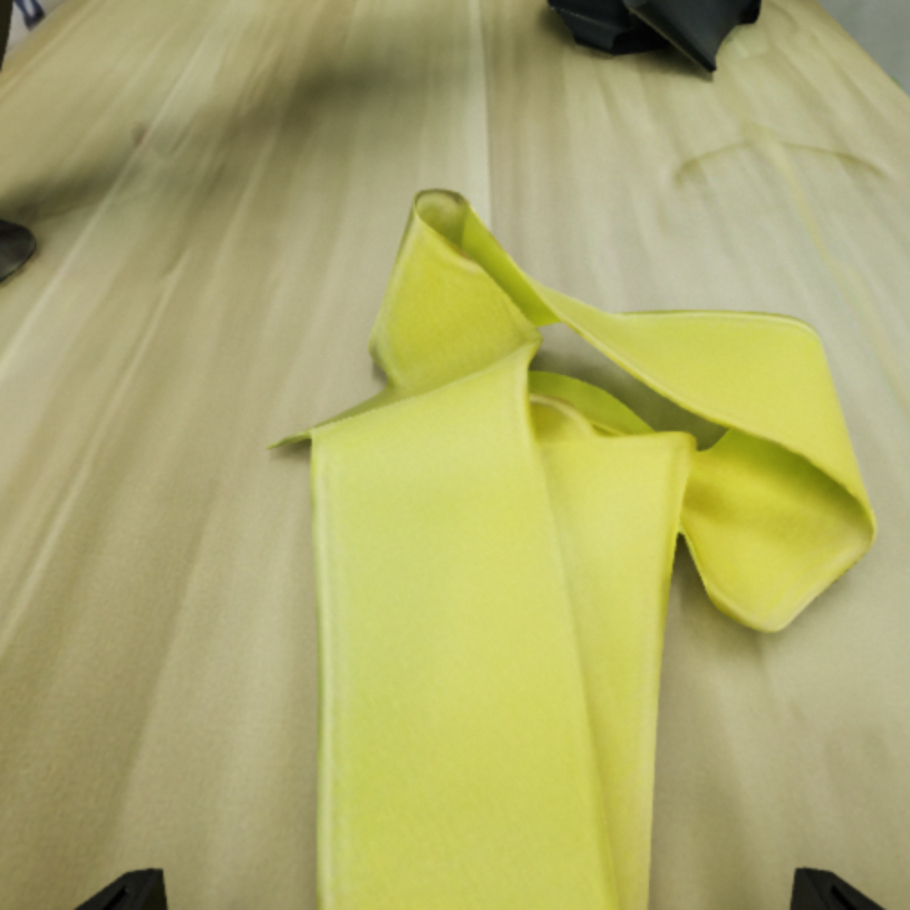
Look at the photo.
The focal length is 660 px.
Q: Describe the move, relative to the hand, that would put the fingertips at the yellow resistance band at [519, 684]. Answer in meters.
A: 0.01 to the right, 0.01 up, 0.03 forward
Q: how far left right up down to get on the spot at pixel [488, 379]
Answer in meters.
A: 0.00 to the right, 0.06 up
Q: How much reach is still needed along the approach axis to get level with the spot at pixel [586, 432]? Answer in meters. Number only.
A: 0.08
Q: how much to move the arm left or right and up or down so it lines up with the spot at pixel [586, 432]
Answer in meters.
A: 0.03 to the right, 0.05 up
